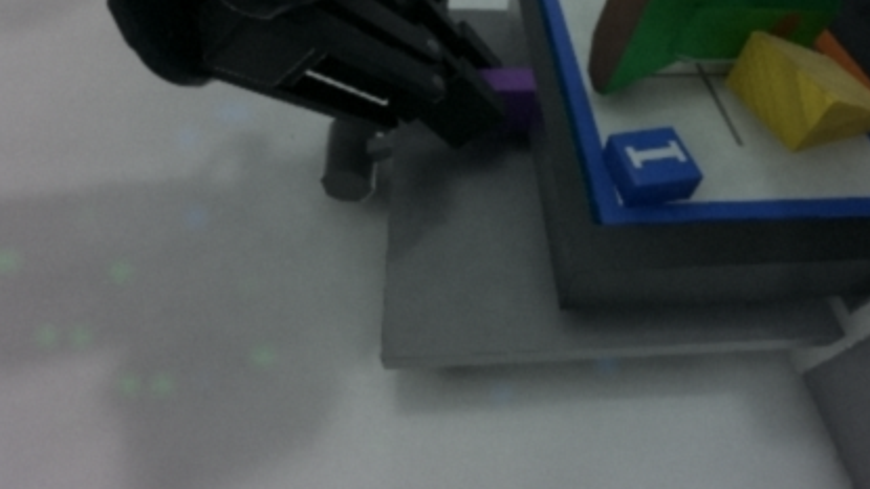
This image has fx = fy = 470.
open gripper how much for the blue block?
0.7 inches.
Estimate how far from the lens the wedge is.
4.1 inches.
